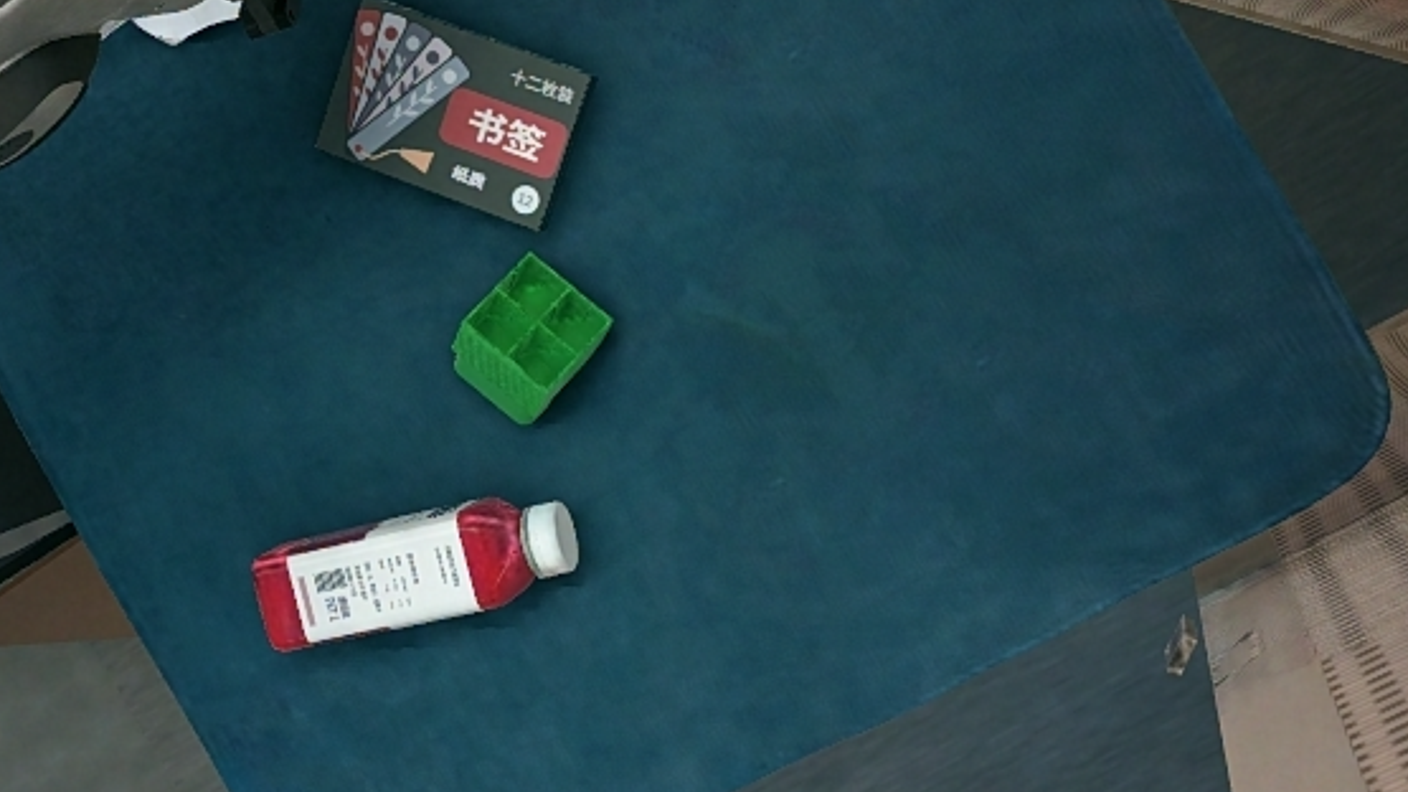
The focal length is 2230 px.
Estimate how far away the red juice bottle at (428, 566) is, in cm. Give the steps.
Actual size ~ 16.4 cm
Opposite edges: (259, 604), (529, 544)
Size in the image = sqrt((529 - 259)**2 + (604 - 544)**2) = 277 px
Depth = focal length * actual size / size in the image = 2230 * 16.4 / 277 = 132.0 cm
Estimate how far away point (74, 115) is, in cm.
135.2
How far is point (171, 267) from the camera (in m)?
1.346
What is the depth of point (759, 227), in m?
1.256
